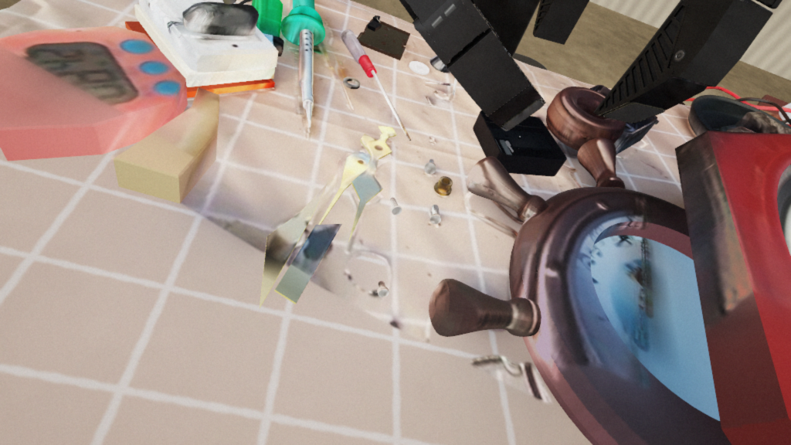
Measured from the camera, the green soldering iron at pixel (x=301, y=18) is 31 cm away.
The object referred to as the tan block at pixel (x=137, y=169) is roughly 5 cm long.
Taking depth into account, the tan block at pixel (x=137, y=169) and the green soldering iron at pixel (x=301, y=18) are 19 cm apart.
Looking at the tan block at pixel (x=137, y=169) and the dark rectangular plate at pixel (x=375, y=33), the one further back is the dark rectangular plate.
